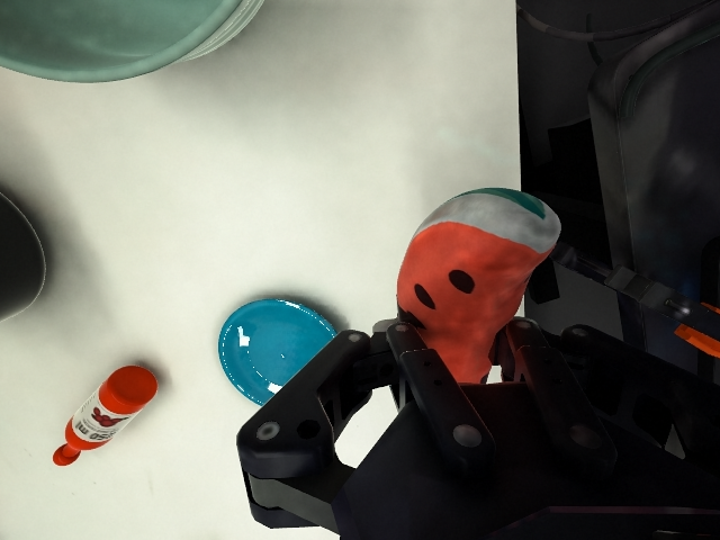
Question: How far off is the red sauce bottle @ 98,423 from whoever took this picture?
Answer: 242 mm, roughly.

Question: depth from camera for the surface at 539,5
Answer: Roughly 781 mm.

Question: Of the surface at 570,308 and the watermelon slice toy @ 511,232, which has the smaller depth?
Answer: Pretty sure it's the watermelon slice toy @ 511,232.

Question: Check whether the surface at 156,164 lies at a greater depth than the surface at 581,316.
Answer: No

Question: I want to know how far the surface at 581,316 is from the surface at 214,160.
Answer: 1215 mm

